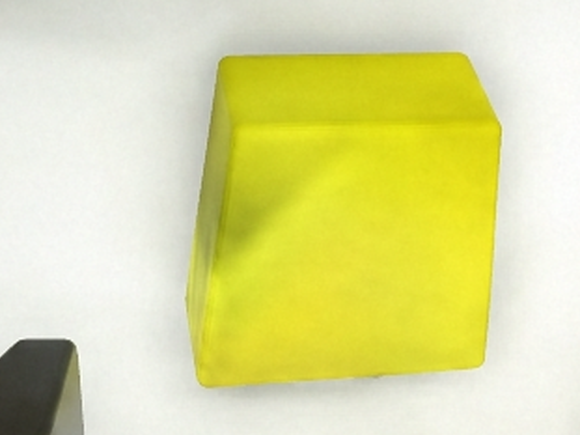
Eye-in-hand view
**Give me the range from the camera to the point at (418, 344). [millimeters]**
143

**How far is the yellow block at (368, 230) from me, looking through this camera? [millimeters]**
137

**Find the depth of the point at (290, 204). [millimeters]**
136

